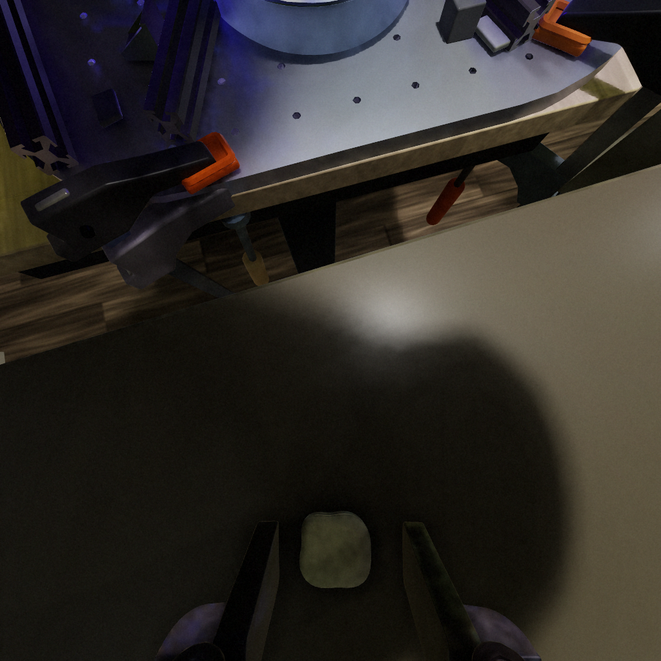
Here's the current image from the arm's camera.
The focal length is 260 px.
### For alignment with the point at (595, 207), how should the TCP move across and up or down in its own frame? Report lengths in metres.
Right by 0.116 metres, up by 0.134 metres.

### Is the gripper lined up with the point at (592, 408) to within 0.05 metres?
No.

### lateral/vertical alignment correction for the point at (263, 51)
Report lengths in metres.
Left by 0.049 metres, up by 0.268 metres.

### What depth would a depth sensor at the camera report for the point at (263, 51)? Report lengths in metres.
0.172 metres.

### distance camera the point at (595, 207)
Report lengths in metres.
0.116 metres.

### How much more must the gripper move forward for its fingers to be level with the point at (592, 408)? Report lengths in metres.
0.010 metres.

